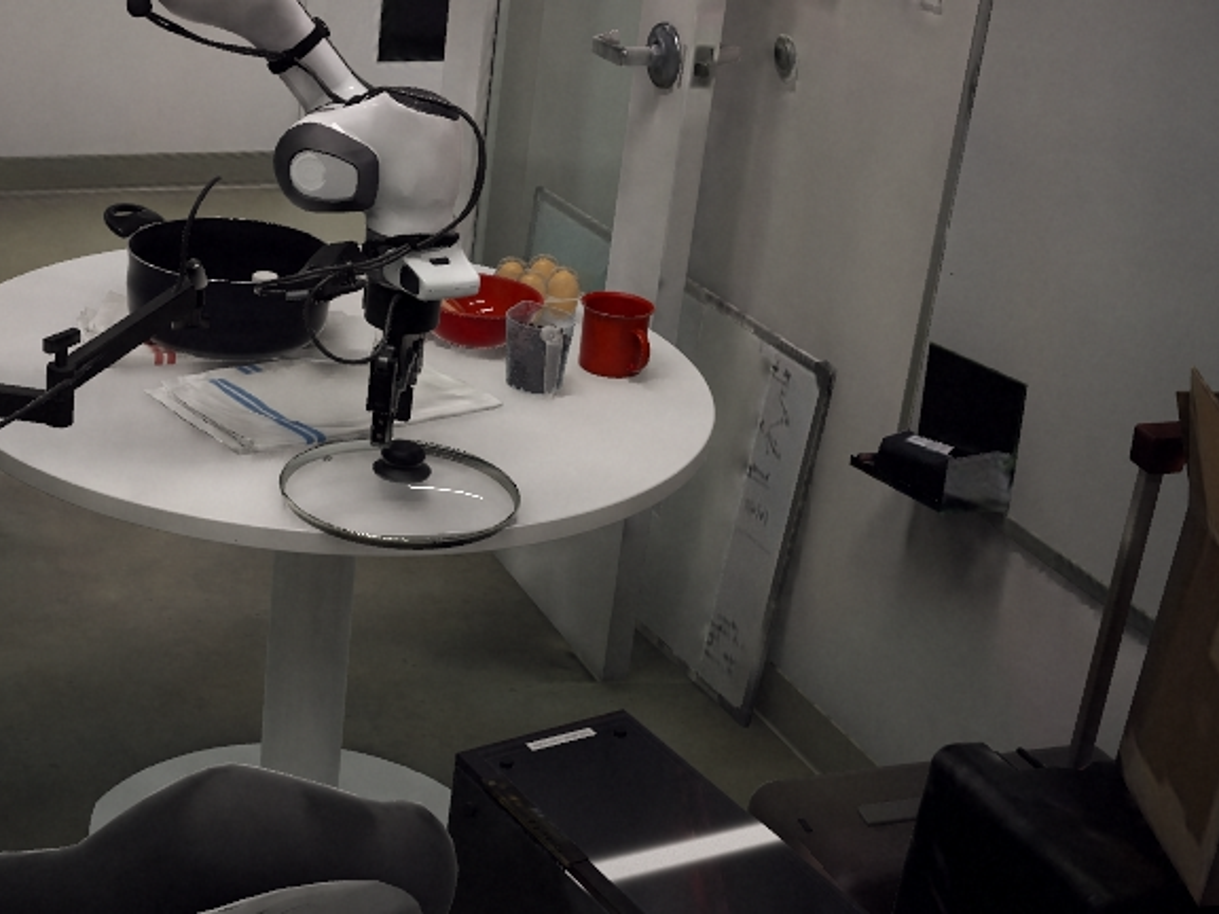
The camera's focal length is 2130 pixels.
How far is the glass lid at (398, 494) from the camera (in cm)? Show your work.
Actual size ≈ 24.4 cm
Endpoints: (281, 494), (520, 494)
Size in pixels = 520 - 281 = 239 px
Depth = focal length × actual size / size in pixels = 2130 × 24.4 / 239 = 217.5 cm
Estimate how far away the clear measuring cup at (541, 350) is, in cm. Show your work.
Actual size ≈ 7.2 cm
Endpoints: (506, 343), (567, 356)
Size in pixels = √((567 - 506)² + (356 - 343)²) = 62 px
Depth = focal length × actual size / size in pixels = 2130 × 7.2 / 62 = 247.4 cm
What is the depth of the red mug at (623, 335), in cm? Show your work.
Actual size ≈ 8.1 cm
Endpoints: (582, 334), (647, 336)
Size in pixels = √((647 - 582)² + (336 - 334)²) = 65 px
Depth = focal length × actual size / size in pixels = 2130 × 8.1 / 65 = 265.4 cm
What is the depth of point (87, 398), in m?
2.328
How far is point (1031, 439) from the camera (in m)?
2.585
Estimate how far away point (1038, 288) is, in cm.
255.5
